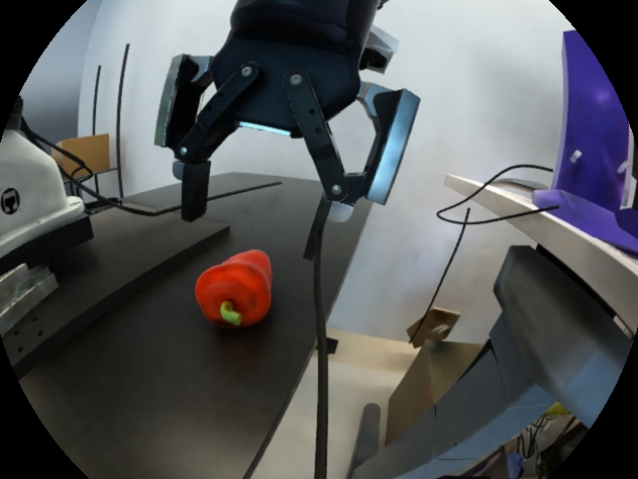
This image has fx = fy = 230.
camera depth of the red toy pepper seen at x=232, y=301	136 millimetres
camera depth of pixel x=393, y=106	94 millimetres
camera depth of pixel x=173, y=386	94 millimetres
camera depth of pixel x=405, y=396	562 millimetres
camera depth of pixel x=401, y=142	97 millimetres
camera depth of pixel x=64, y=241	113 millimetres
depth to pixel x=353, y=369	862 millimetres
